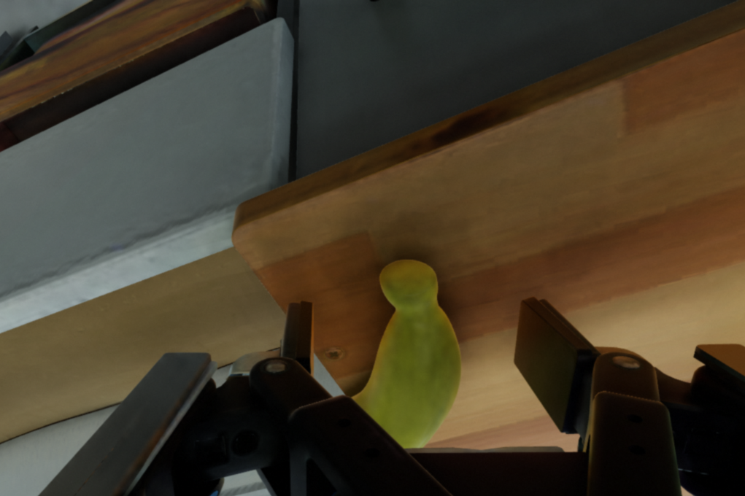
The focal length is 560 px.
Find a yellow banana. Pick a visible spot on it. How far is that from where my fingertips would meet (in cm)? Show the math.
Where the fingertips would meet: at (413, 319), depth ~ 17.2 cm
Yellow banana: at (408, 385), depth ~ 16.4 cm
Ahead = object depth - fingertip depth = 16.4 - 17.2 = -0.8 cm
Right of the fingertips ~ -0.2 cm
Down from the fingertips ~ 1.9 cm
Distance = sqrt(ahead**2 + right**2 + down**2) = sqrt((-0.8)**2 + (-0.2)**2 + 1.9**2) = 2.1 cm
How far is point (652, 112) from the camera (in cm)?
13.6
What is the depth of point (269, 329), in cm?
33.8
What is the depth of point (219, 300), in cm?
31.1
